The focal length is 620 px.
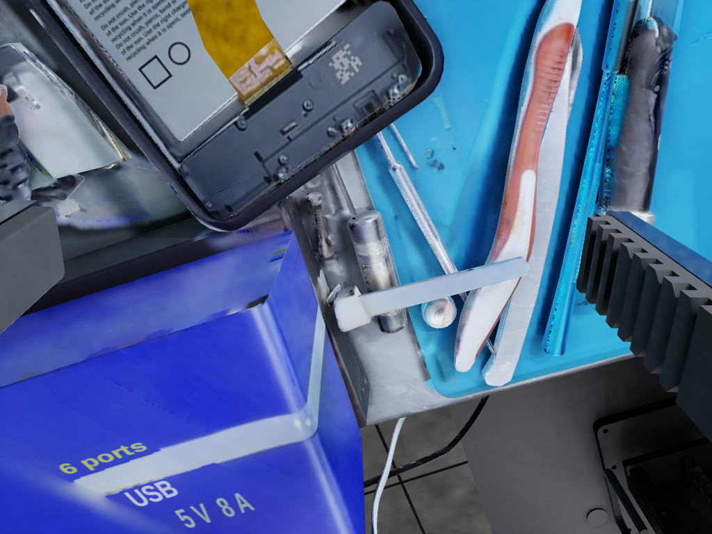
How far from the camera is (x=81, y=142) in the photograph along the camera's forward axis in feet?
0.646

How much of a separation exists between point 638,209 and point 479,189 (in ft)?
0.167

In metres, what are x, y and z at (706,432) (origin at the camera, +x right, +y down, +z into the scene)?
(0.036, 0.017, 0.064)

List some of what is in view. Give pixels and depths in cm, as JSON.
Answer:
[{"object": "red white toothbrush", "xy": [528, 143], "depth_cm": 19.2}, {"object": "small metal cylinder", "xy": [373, 238], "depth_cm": 20.6}, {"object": "bolt", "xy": [322, 248], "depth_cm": 21.3}]

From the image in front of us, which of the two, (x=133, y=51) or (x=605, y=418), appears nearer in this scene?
(x=133, y=51)

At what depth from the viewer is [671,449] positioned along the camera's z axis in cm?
74.6

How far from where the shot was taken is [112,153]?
0.651 feet

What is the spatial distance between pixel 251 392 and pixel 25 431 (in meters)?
0.054

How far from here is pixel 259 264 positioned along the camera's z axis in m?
0.165

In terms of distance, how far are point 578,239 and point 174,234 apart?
134 millimetres

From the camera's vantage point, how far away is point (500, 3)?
0.624 feet

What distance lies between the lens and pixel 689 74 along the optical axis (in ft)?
0.653

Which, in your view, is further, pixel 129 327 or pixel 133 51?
pixel 133 51

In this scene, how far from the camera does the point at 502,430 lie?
789mm

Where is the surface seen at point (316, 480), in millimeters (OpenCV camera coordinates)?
(-10, 52, 152)

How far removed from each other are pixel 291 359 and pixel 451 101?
10.5 cm

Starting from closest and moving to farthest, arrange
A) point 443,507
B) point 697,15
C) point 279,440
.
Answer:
1. point 279,440
2. point 697,15
3. point 443,507

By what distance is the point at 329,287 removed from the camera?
0.227 meters
